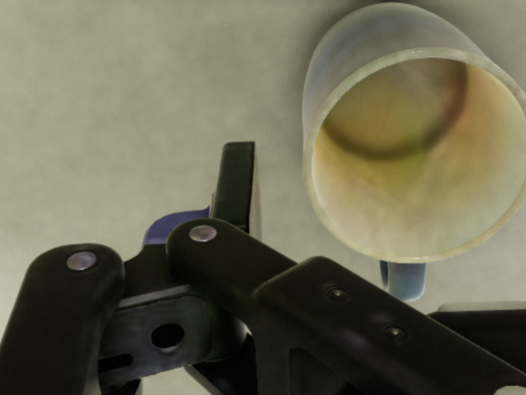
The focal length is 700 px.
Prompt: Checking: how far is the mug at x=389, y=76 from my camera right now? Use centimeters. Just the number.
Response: 23.2

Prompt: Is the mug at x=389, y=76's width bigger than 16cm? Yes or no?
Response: no

